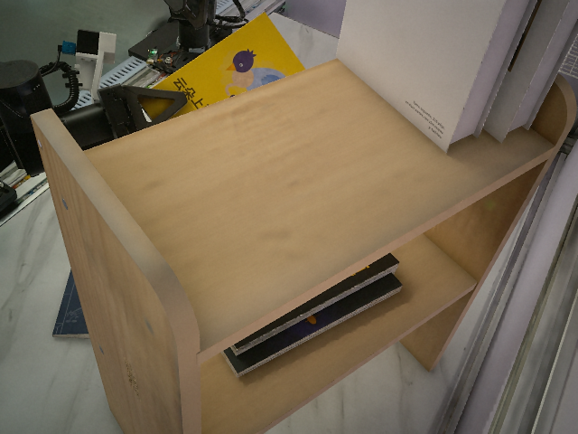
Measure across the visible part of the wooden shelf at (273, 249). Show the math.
True size ~ 43.4 cm
Endpoints: (75, 285), (527, 205)
Size in pixels = sqrt((527 - 75)**2 + (285 - 205)**2) = 459 px
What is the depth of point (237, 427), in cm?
56.7
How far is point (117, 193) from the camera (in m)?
0.457
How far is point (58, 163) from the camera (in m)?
0.418
